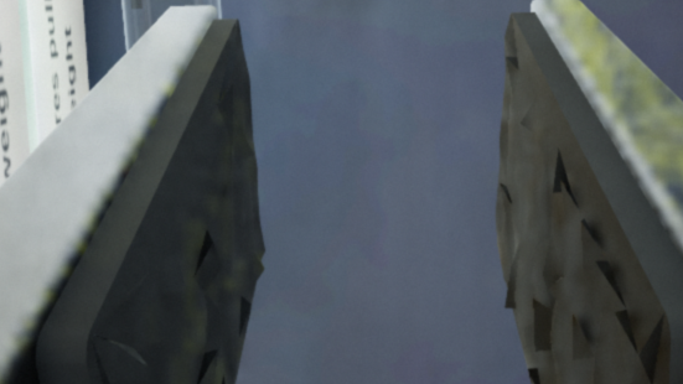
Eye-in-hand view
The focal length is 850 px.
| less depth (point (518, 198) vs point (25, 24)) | point (518, 198) |
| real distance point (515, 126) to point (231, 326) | 2.7 centimetres |
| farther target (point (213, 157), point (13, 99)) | point (13, 99) |
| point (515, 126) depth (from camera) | 6.7 centimetres |
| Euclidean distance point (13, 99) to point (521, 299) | 11.1 centimetres |
